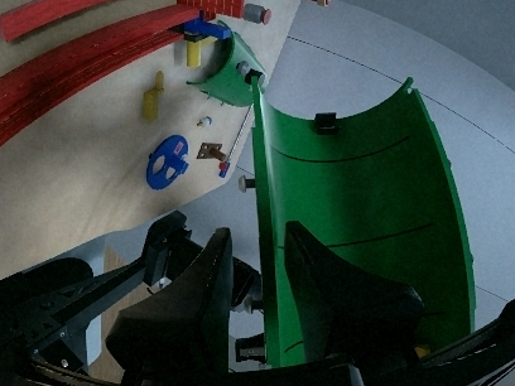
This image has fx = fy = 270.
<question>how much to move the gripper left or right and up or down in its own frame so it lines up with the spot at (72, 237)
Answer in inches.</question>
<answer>Move 9.3 inches to the left and 4.7 inches down.</answer>
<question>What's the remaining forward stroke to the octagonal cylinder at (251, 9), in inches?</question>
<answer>Approximately 14.6 inches.</answer>
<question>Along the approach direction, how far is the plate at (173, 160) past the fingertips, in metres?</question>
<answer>Around 0.309 metres forward.</answer>
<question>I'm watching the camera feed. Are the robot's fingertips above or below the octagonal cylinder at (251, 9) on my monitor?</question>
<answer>The robot's fingertips appear below the octagonal cylinder at (251, 9) in the photo.</answer>
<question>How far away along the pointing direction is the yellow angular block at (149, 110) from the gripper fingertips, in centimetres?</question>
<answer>Looks like 22.6 centimetres.</answer>
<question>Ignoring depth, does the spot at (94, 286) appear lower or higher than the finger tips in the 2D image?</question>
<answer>In the 2D image, the spot at (94, 286) appears lower than the finger tips.</answer>
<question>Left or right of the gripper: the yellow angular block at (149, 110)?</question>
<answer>I'd say left.</answer>
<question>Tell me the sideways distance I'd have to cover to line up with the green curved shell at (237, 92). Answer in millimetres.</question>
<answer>My estimate is 15 millimetres to the left.</answer>
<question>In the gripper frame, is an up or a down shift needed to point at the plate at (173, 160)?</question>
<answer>The gripper should go down.</answer>
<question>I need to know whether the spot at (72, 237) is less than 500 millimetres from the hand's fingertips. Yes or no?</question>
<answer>yes</answer>
